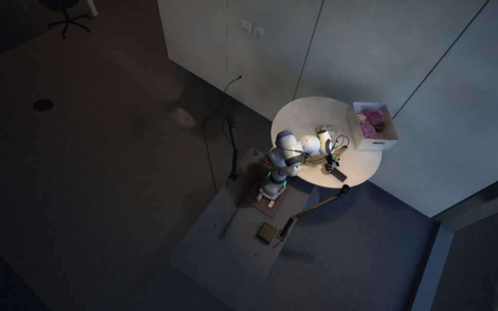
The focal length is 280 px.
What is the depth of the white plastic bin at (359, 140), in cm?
232.4
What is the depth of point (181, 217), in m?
2.94
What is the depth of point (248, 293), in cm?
180.1
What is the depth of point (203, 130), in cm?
355.7
